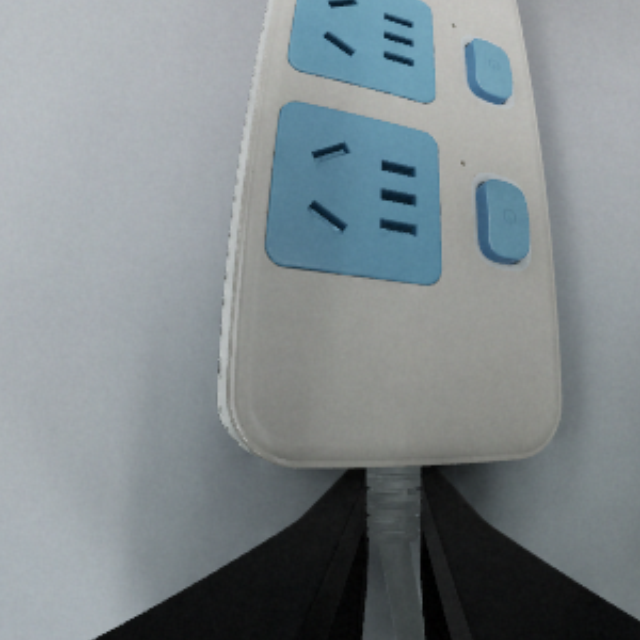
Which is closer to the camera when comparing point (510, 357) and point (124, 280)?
point (510, 357)

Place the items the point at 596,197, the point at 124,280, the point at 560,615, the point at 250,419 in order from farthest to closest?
1. the point at 124,280
2. the point at 596,197
3. the point at 250,419
4. the point at 560,615

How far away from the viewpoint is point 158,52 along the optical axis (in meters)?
0.187

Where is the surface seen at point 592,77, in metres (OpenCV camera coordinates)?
(0.095, -0.088, 0.152)

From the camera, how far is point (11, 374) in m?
0.170

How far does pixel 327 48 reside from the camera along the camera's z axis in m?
0.099

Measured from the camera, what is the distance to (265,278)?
0.086m

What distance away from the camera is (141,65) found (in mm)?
187

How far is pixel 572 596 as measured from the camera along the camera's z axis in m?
0.043

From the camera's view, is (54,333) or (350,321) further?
(54,333)

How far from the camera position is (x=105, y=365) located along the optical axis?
16.2 cm

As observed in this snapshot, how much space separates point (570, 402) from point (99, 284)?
157mm

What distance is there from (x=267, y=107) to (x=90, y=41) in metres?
0.167

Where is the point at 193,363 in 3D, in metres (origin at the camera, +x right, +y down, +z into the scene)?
(-0.040, 0.014, 0.157)

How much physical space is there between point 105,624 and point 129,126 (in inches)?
7.04

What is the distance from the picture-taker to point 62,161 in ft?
0.604

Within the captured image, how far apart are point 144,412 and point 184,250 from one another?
2.11 inches

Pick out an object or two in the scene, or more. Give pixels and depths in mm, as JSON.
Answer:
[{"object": "white power strip", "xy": [378, 301], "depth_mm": 91}]
